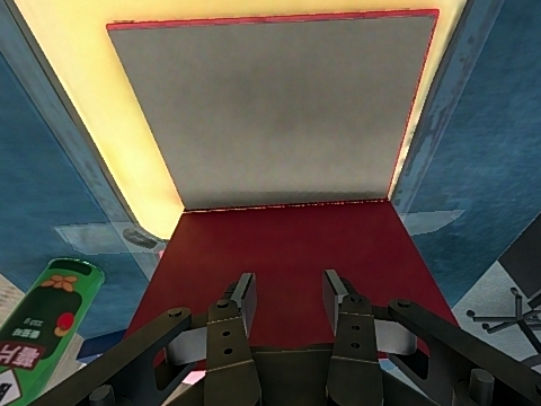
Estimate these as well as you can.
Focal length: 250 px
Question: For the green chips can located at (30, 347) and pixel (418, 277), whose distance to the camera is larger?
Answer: the green chips can located at (30, 347)

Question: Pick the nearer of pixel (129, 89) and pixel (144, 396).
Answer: pixel (144, 396)

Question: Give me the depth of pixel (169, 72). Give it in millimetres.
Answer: roughly 199 mm

